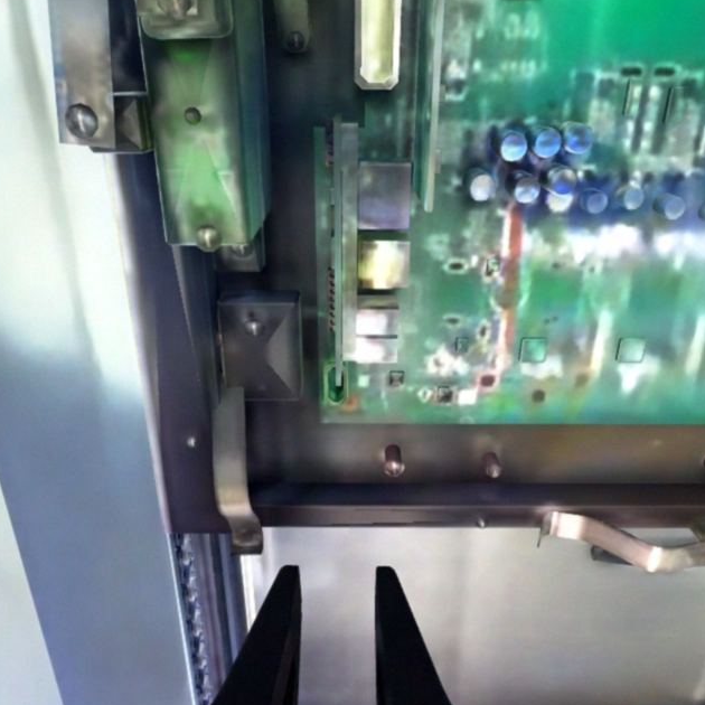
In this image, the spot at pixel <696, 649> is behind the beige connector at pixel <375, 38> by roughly 0.243 metres.
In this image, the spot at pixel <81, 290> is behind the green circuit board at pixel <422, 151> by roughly 0.025 metres.
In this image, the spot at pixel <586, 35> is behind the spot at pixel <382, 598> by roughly 0.056 metres.
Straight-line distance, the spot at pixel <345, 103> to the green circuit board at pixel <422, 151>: 0.032 metres.
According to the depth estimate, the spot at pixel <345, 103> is 0.170 metres from the camera.
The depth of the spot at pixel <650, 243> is 0.185 metres.
